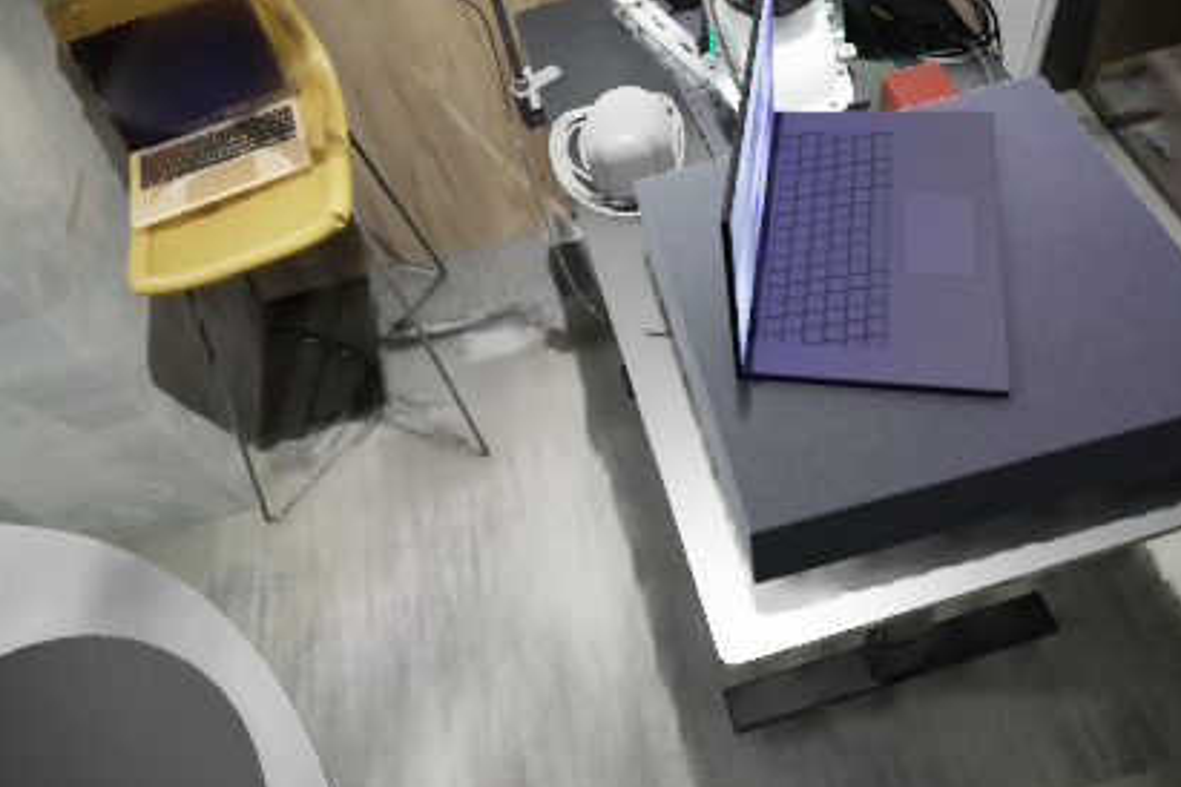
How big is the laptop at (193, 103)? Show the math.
True size ≈ 35.0 cm
Endpoints: (159, 8), (226, 196)
Apparent size = √((226 − 159)² + (196 − 8)²) = 200 px
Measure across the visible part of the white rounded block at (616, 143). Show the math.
True size ≈ 10.7 cm
Endpoints: (583, 143), (672, 143)
Apparent size = 672 − 583 = 89 px
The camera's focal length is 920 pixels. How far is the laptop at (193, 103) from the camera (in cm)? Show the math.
Distance from the camera = focal length × true size ÷ apparent size = 920 × 35.0 ÷ 200 = 161.0 cm
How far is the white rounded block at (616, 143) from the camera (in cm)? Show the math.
Distance from the camera = focal length × true size ÷ apparent size = 920 × 10.7 ÷ 89 = 110.6 cm
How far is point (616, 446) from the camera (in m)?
1.995
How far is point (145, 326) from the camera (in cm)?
174.8
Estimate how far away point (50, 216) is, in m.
1.527
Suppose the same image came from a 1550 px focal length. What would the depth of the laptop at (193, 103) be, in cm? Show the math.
Distance from the camera = focal length × true size ÷ apparent size = 1550 × 35.0 ÷ 200 = 271.2 cm
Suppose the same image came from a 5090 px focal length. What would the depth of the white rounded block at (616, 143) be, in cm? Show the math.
Distance from the camera = focal length × true size ÷ apparent size = 5090 × 10.7 ÷ 89 = 611.9 cm
